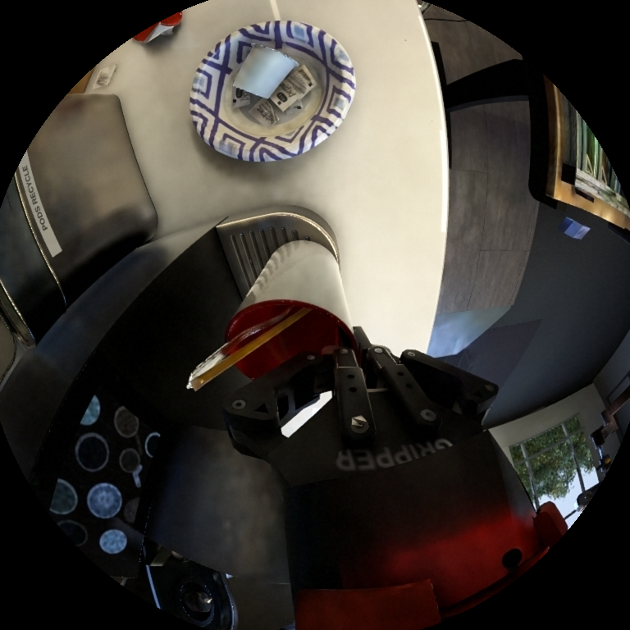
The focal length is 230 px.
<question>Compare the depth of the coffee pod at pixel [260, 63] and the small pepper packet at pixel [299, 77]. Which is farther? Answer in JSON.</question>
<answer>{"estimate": "small pepper packet"}</answer>
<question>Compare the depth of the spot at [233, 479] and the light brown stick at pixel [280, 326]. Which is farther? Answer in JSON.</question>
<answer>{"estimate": "light brown stick at pixel [280, 326]"}</answer>
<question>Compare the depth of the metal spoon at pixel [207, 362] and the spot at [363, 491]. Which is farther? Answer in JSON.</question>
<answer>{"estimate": "metal spoon at pixel [207, 362]"}</answer>
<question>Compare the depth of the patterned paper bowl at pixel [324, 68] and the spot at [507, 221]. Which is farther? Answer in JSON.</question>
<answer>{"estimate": "spot at [507, 221]"}</answer>
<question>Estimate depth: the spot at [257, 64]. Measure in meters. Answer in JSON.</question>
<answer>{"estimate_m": 0.101}</answer>
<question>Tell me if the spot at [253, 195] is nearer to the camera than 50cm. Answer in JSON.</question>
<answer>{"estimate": true}</answer>
